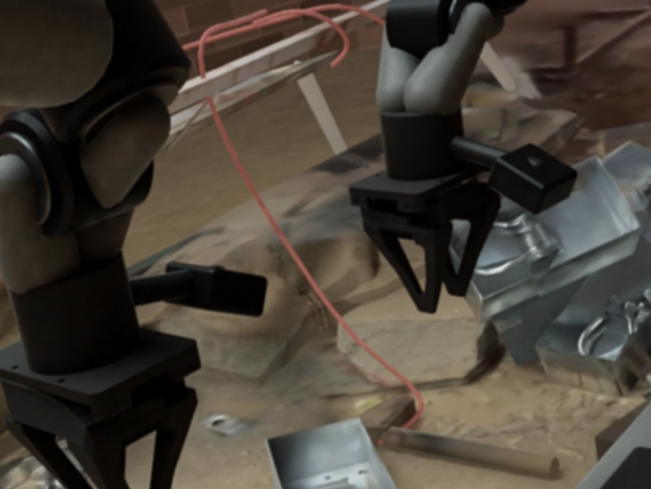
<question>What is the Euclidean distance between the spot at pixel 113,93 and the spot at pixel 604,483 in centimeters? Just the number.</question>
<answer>36.8</answer>
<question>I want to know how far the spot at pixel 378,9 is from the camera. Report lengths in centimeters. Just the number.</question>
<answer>134.2</answer>
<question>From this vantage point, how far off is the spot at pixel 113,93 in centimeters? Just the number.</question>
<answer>44.9</answer>
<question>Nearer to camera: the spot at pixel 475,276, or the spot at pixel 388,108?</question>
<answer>spot at pixel 388,108</answer>
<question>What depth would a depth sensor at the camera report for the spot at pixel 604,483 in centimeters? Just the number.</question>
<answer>65.1</answer>
